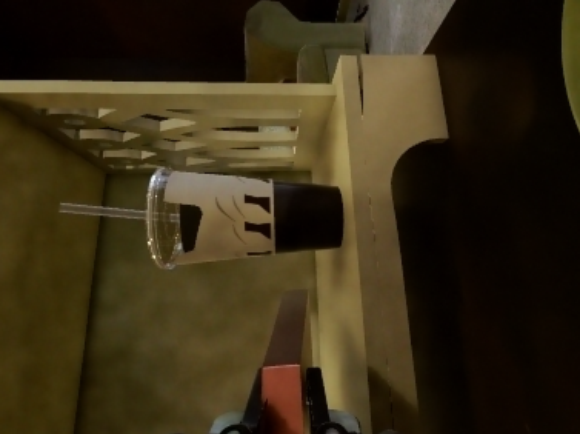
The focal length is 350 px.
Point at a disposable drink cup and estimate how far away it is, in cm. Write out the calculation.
Pixel: (219, 223)
Edges: (155, 218), (342, 218)
Apparent size = 342 - 155 = 187 px
True size ≈ 15.0 cm
Distance = focal length * true size / apparent size = 350 * 15.0 / 187 = 28.1 cm
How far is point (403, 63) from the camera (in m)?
0.307
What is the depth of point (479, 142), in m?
0.249
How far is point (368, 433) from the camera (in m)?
0.233
